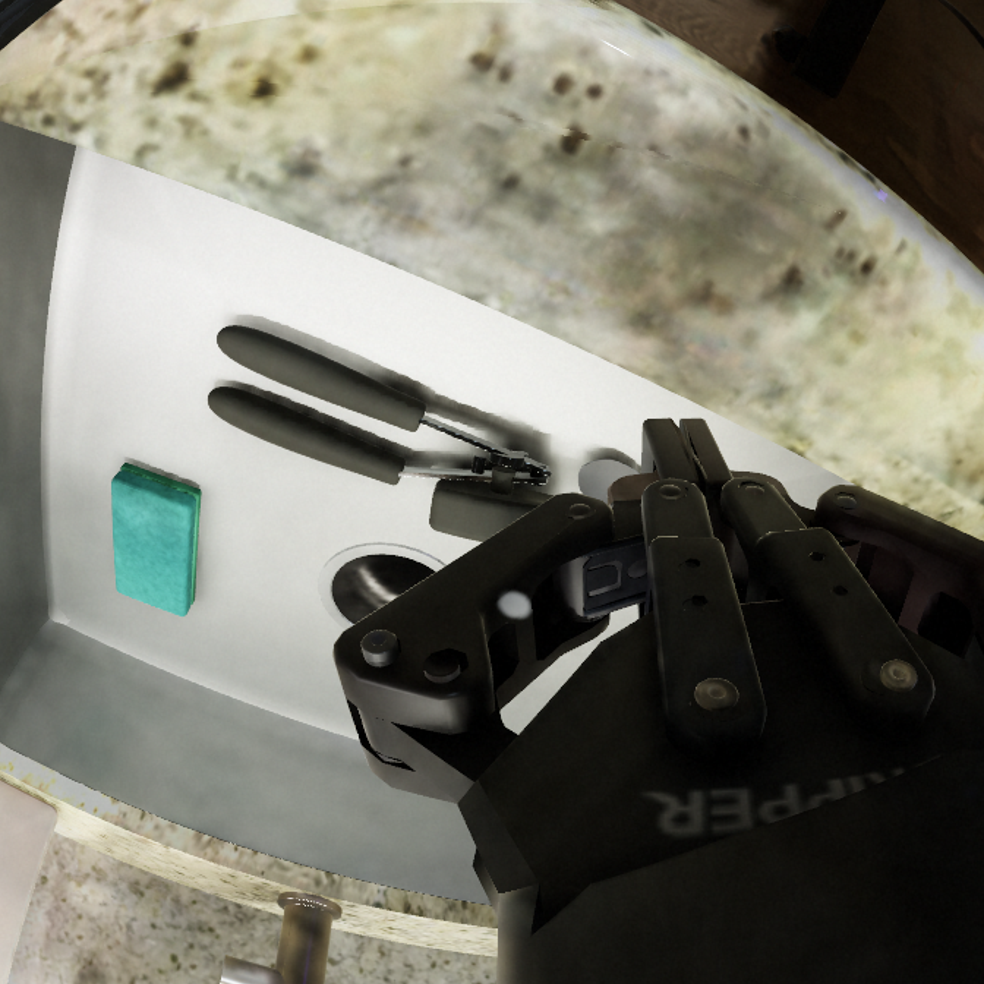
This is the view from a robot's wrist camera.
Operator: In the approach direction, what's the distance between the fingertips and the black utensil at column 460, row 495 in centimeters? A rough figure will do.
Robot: 14 cm more.
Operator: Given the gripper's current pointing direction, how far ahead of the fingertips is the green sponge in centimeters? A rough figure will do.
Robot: Still 15 cm.
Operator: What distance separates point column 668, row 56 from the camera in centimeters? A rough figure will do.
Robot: Somewhere near 14 cm.
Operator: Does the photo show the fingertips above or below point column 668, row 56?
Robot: In the photo, the fingertips are below point column 668, row 56.
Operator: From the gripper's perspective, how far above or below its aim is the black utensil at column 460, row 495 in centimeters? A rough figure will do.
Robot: The black utensil at column 460, row 495 is 9 cm down.
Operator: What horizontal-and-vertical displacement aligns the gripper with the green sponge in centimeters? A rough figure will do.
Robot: 29 cm to the left and 12 cm down, roughly.
